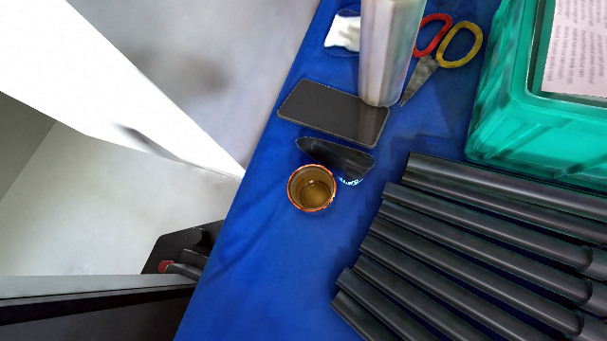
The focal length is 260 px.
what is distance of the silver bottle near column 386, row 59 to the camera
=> 31.3 centimeters.
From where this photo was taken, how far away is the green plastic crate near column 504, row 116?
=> 26.3 centimeters.
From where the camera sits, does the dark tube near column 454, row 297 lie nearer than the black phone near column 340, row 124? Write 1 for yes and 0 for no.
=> 1
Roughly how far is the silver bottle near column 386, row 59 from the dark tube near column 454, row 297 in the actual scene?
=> 28.2 centimeters.
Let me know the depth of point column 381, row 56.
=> 31.1 centimeters.
